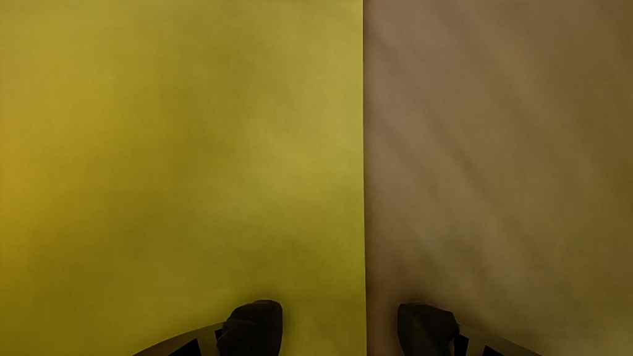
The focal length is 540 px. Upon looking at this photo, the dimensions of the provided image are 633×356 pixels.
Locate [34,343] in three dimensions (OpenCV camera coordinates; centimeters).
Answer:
(-6.7, 4.0, 12.9)

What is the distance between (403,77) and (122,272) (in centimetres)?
7.7

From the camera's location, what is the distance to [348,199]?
0.389 feet

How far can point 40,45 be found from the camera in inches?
4.41

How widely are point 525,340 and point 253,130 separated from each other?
8.1cm

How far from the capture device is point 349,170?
117 mm

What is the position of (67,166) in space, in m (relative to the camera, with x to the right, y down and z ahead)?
(-0.055, -0.003, 0.118)

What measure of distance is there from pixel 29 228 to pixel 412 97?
0.090m

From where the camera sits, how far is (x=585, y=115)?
115mm

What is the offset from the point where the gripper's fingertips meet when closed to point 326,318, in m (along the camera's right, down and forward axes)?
(-0.001, -0.003, 0.007)

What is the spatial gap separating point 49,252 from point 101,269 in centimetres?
1.2

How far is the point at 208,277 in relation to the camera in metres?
0.124

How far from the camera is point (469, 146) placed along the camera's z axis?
11.7 cm

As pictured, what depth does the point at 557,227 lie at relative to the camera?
0.121m

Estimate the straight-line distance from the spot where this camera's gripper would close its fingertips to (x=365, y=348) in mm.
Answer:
13

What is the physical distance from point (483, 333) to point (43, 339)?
0.101 metres

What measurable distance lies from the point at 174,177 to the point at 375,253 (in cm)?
4.8

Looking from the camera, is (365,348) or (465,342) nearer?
(465,342)

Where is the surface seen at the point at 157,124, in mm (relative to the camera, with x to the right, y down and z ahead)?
(-34, -11, 115)

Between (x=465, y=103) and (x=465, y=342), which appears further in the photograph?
(x=465, y=103)

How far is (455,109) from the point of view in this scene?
0.116m

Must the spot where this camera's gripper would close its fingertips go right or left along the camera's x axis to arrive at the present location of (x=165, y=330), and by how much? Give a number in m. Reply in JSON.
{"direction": "left", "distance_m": 0.038}

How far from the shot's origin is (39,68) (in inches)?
4.45
